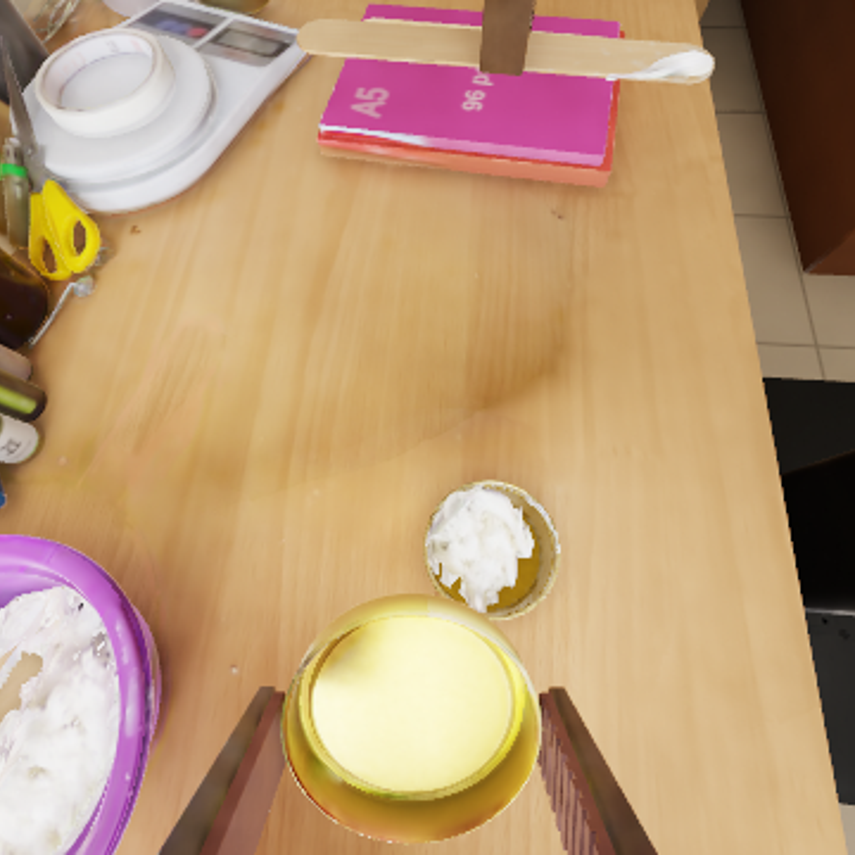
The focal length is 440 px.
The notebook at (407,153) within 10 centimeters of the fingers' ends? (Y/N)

N

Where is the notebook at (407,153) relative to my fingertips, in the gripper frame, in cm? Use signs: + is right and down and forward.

[-0.7, -25.0, 23.4]

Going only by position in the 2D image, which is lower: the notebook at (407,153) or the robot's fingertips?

the robot's fingertips

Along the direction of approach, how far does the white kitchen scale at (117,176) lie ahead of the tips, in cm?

21.5

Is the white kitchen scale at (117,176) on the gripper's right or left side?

left

